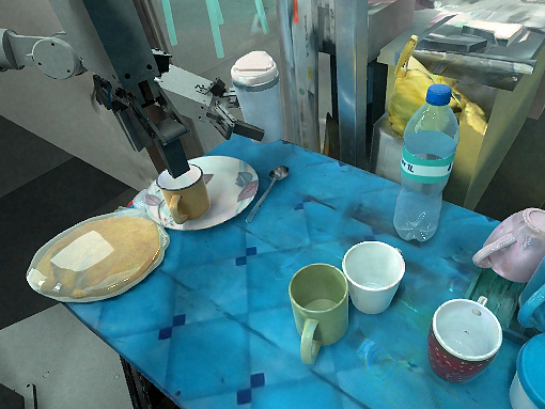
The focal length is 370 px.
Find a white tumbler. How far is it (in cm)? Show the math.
Location: (262, 97)
Endpoints: (242, 112), (280, 106)
Size in pixels = sqrt((280 - 242)^2 + (112 - 106)^2) = 38 px
Real size ≈ 7.5 cm
Distance = focal length * real size / size in pixels = 370 * 7.5 / 38 = 73.0 cm
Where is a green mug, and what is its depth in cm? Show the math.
Location: (312, 288)
Endpoints: (313, 263), (329, 344)
Size in pixels = sqrt((329 - 313)^2 + (344 - 263)^2) = 83 px
Real size ≈ 11.9 cm
Distance = focal length * real size / size in pixels = 370 * 11.9 / 83 = 53.0 cm
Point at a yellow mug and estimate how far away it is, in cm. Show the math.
Location: (192, 188)
Endpoints: (164, 199), (206, 185)
Size in pixels = sqrt((206 - 164)^2 + (199 - 185)^2) = 44 px
Real size ≈ 7.9 cm
Distance = focal length * real size / size in pixels = 370 * 7.9 / 44 = 66.4 cm
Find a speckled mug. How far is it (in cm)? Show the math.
Location: (452, 358)
Endpoints: (459, 299), (468, 382)
Size in pixels = sqrt((468 - 459)^2 + (382 - 299)^2) = 83 px
Real size ≈ 10.4 cm
Distance = focal length * real size / size in pixels = 370 * 10.4 / 83 = 46.4 cm
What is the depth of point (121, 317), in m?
0.595
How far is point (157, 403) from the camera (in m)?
1.175
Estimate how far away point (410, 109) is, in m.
0.804
